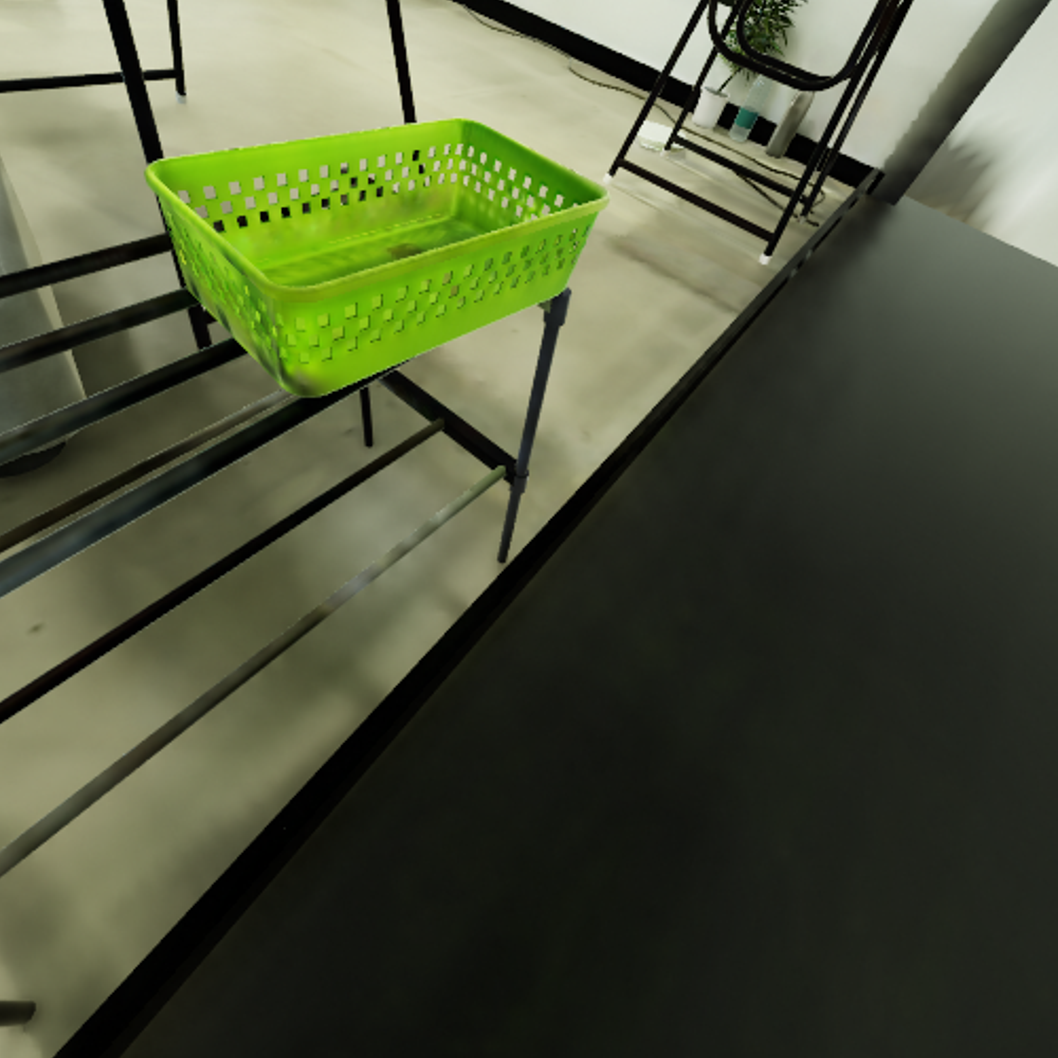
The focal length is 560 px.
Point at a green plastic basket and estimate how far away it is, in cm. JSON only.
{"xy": [284, 309], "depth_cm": 27.7}
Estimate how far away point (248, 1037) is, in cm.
43.0
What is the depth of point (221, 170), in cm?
35.9
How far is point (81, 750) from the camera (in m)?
0.524
